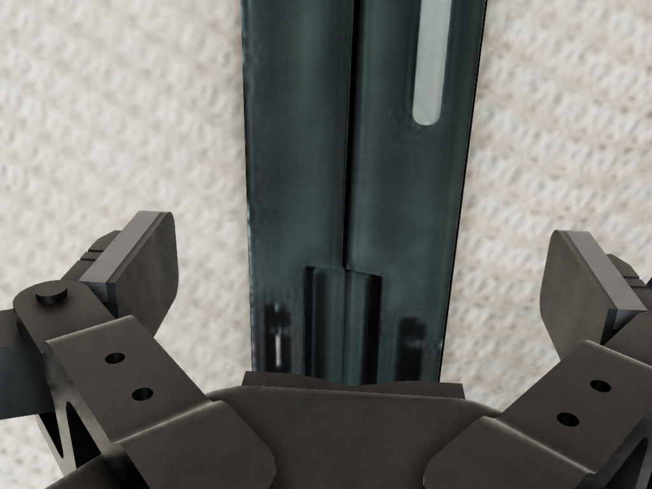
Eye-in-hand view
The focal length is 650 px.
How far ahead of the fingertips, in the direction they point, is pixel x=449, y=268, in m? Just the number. 0.035
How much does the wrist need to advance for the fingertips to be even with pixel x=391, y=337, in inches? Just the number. 1.4
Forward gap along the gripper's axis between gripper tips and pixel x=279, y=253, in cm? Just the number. 3.5
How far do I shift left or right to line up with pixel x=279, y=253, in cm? 2.4 left
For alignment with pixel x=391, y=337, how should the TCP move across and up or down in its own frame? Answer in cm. 1.1 right, then 4.7 down
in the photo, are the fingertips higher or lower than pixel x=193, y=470 higher
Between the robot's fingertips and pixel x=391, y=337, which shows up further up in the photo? the robot's fingertips
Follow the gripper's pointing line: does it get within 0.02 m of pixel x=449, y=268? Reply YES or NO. NO
